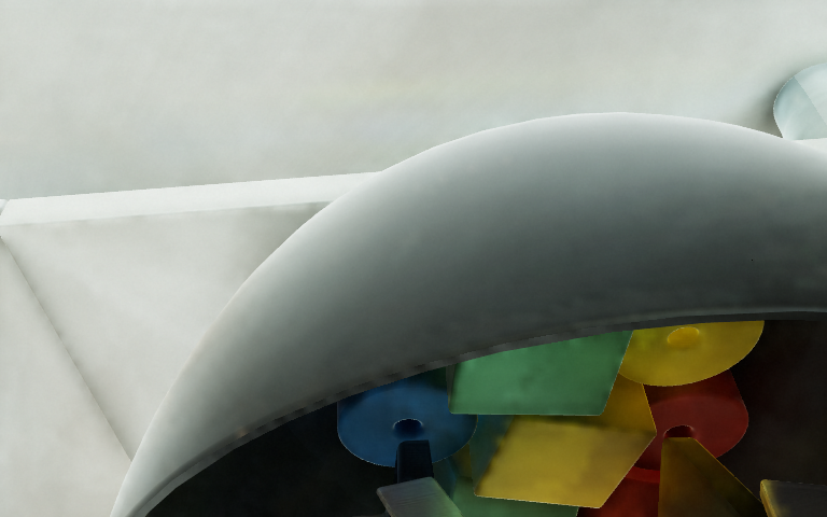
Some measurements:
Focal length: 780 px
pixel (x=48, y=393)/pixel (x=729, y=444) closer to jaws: Pixel (x=729, y=444)
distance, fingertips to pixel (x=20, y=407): 11 centimetres
